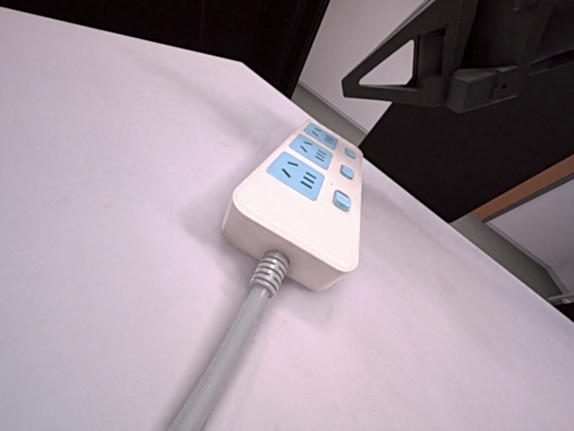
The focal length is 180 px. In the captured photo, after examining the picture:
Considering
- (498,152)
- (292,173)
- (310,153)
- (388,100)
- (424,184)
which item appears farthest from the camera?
(424,184)

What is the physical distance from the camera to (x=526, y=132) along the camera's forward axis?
464 millimetres

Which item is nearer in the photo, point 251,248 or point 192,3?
point 251,248

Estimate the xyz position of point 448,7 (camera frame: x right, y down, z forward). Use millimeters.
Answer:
(101, -130, 113)

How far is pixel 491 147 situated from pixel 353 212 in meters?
0.692

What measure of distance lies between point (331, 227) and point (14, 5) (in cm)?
130.8

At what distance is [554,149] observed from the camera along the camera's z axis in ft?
1.478

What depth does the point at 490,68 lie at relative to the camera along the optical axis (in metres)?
0.118

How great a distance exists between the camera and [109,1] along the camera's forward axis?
2.311 ft

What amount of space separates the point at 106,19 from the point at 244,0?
0.714 m

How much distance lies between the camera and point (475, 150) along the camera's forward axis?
52.9 centimetres

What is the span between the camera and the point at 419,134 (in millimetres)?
585

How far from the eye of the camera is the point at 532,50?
10.0 cm

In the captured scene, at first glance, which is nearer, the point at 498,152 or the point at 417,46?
the point at 417,46

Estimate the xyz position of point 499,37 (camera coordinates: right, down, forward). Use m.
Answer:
(0.135, -0.112, 0.114)

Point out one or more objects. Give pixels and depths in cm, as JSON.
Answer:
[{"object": "white power strip", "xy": [296, 201], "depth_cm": 9.7}]

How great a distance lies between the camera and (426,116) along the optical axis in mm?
557

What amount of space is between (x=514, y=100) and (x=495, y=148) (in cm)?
11.6
